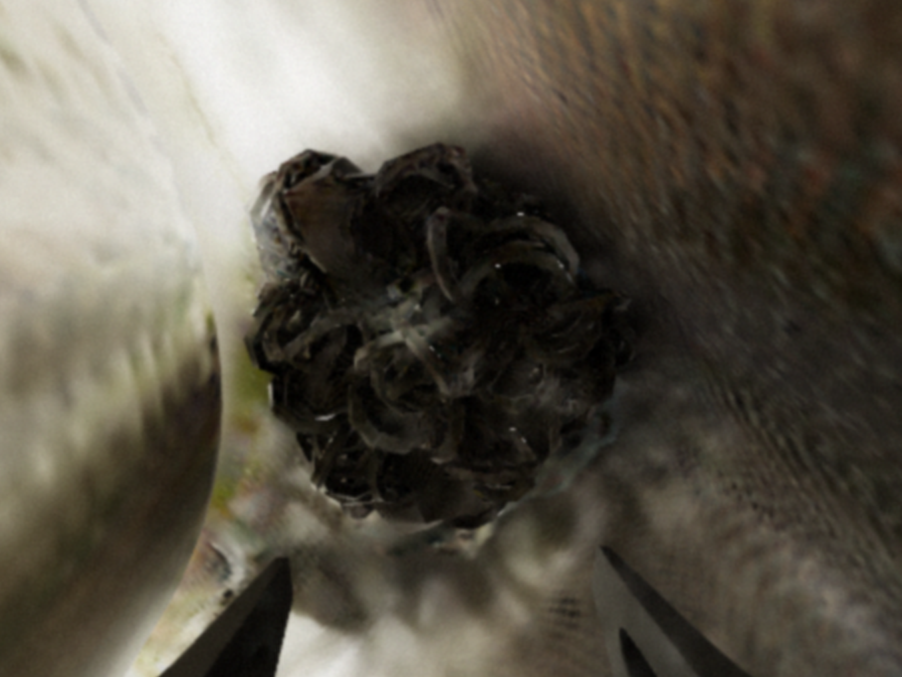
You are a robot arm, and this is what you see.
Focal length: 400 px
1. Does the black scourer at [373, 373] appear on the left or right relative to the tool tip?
Left.
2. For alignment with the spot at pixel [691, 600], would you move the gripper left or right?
Right.
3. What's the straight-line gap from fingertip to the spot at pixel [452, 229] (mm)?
Around 86 mm.
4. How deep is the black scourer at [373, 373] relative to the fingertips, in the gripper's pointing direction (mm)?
Around 18 mm.
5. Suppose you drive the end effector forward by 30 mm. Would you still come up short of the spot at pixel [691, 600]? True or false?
False.
